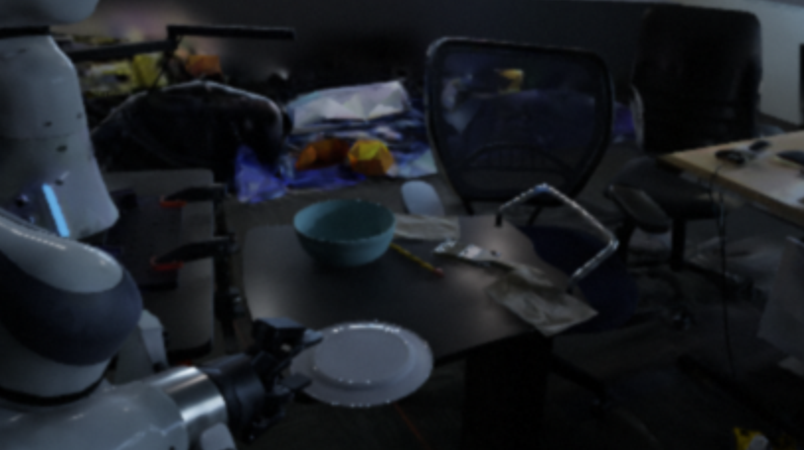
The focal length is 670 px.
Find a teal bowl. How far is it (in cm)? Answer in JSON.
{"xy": [348, 224], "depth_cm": 123.1}
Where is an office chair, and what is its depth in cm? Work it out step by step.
Pixel: (504, 115)
Endpoints: (426, 127), (614, 127)
Size in the image = 614 - 426 = 188 px
Real size ≈ 52.5 cm
Depth = focal length * real size / size in the image = 670 * 52.5 / 188 = 187.1 cm
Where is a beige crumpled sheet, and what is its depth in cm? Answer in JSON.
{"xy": [536, 306], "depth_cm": 106.0}
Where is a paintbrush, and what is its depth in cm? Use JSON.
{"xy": [469, 255], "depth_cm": 118.7}
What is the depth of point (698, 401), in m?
2.018
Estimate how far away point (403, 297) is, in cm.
107.5
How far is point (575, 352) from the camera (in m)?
2.188
